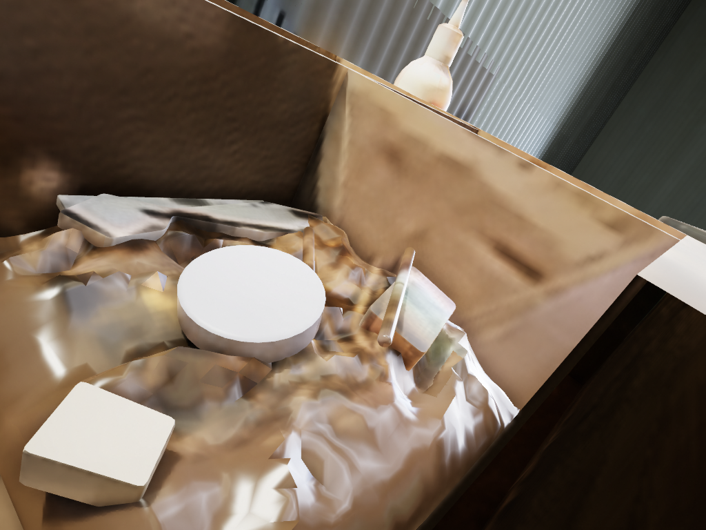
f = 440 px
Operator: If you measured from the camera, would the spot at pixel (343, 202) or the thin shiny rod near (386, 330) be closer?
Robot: The thin shiny rod near (386, 330) is nearer.
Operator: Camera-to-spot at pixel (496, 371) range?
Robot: Depth: 4.9 in.
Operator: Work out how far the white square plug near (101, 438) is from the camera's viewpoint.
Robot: I'd estimate 2.1 in.
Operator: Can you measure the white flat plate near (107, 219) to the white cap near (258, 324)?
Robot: approx 1.7 in
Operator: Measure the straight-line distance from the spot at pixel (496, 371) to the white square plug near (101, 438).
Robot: I'd say 4.0 in.
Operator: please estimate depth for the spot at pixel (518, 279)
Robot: Close to 4.6 in.
